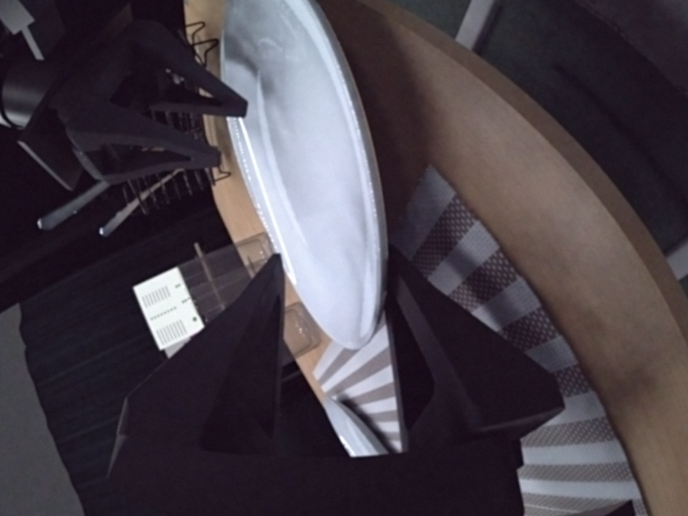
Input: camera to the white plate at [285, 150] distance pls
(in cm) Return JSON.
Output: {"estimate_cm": 17.1}
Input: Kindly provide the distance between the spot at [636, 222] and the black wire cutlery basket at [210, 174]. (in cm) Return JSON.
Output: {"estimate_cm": 41.4}
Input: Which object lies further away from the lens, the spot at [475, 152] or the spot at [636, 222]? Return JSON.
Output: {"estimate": "spot at [475, 152]"}
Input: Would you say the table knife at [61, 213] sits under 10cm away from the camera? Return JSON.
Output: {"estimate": false}
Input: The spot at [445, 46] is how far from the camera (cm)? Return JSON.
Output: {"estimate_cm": 8.1}
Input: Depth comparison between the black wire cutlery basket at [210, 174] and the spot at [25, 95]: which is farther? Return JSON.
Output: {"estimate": "black wire cutlery basket at [210, 174]"}
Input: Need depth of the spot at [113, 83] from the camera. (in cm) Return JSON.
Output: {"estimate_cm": 12.0}
